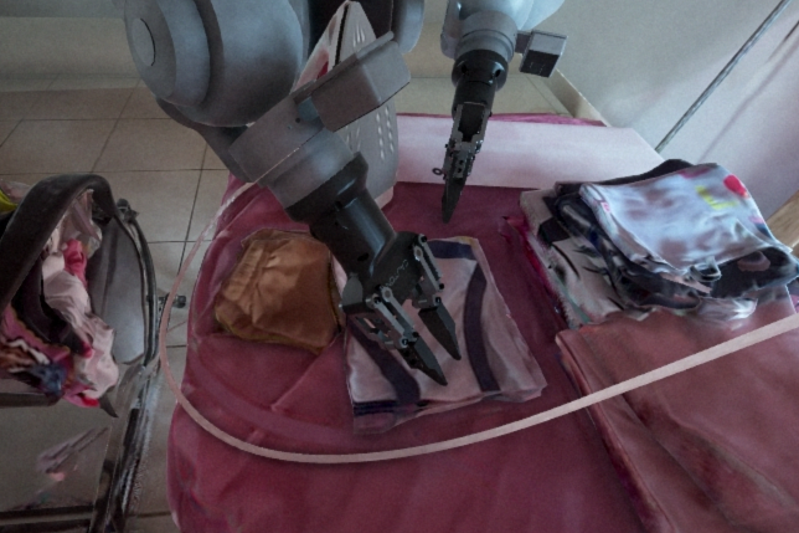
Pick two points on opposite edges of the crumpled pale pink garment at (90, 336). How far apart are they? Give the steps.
True size ≈ 24.9 cm
Edges: (51, 253), (115, 387)
Size in the image = √((115 − 51)² + (387 − 253)²) = 148 px
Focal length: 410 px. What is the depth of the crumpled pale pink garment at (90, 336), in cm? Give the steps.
Depth = focal length × true size ÷ size in the image = 410 × 24.9 ÷ 148 = 69.0 cm
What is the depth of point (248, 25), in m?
0.218
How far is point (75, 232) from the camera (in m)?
0.751
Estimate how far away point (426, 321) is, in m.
0.359
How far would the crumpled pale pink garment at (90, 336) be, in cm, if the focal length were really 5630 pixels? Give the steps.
Depth = focal length × true size ÷ size in the image = 5630 × 24.9 ÷ 148 = 947.2 cm
